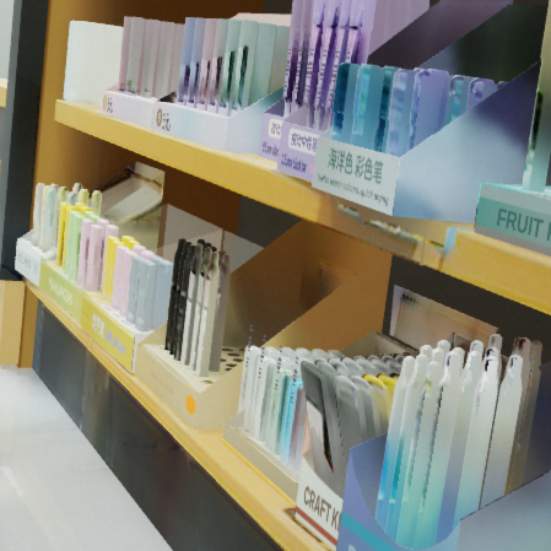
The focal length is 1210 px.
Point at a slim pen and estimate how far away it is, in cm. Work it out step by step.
Position in the image: (206, 319)
Edges: (201, 376), (215, 251)
Apparent size = sqrt((215 - 201)^2 + (376 - 251)^2) = 126 px
True size: about 9.8 cm
Depth = focal length * true size / apparent size = 1210 * 9.8 / 126 = 94.1 cm
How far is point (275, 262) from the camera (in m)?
1.05
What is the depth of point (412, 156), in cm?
62.2
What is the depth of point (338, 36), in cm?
77.3
